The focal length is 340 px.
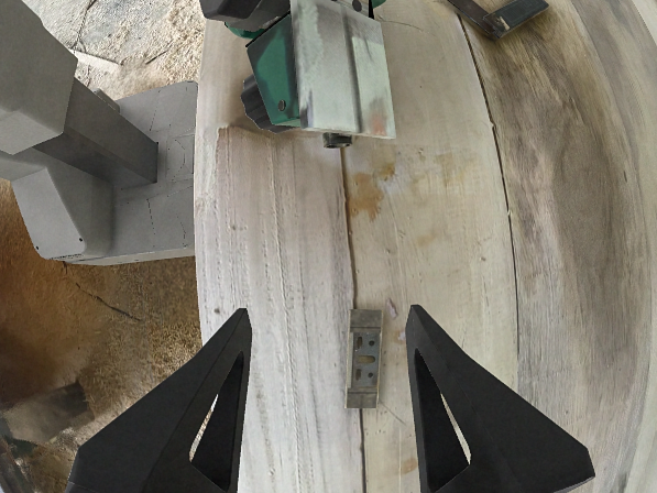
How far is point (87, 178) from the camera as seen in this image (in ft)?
2.294

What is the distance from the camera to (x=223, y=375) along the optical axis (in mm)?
87

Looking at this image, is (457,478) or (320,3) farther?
(320,3)

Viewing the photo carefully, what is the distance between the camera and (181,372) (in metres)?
0.075

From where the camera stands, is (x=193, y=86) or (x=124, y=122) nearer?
(x=124, y=122)

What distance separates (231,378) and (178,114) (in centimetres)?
92.5

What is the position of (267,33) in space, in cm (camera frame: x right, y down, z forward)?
(-3.6, -12.9, 17.3)

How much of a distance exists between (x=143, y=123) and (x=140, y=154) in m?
0.179

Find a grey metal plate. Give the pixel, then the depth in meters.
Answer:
[360,376], 0.252 meters

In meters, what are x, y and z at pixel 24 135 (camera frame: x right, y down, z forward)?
(-0.507, -0.188, 0.378)

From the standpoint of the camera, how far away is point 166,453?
0.051 m

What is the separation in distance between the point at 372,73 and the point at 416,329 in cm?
16.3

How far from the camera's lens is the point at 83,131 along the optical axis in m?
0.494

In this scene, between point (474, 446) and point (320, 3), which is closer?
point (474, 446)

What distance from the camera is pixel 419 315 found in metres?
0.102

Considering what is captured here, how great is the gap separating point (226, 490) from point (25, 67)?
23.12 inches

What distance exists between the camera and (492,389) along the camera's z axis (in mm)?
65

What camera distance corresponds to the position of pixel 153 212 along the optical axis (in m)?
0.808
